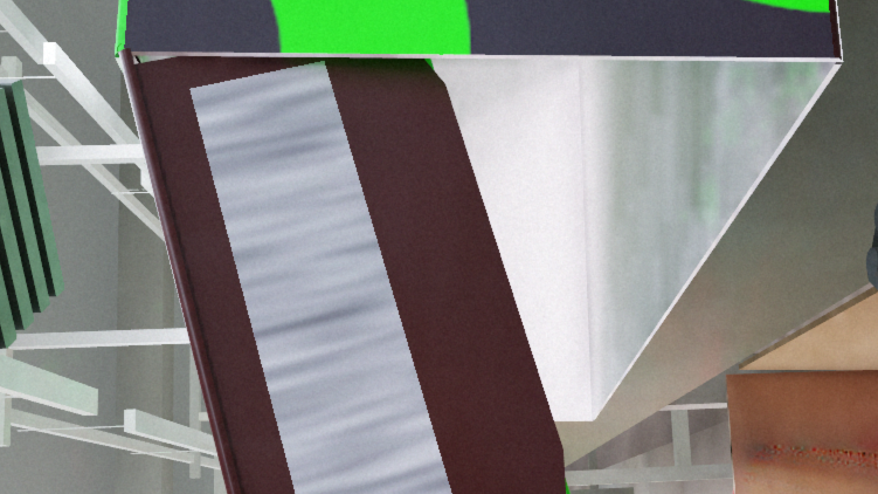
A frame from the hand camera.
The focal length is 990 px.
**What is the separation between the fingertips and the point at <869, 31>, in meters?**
approx. 0.077m

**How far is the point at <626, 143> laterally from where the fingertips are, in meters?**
right 0.028m

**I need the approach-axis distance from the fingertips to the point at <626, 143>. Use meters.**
approx. 0.060m

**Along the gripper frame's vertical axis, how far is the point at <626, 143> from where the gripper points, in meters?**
down 0.014m

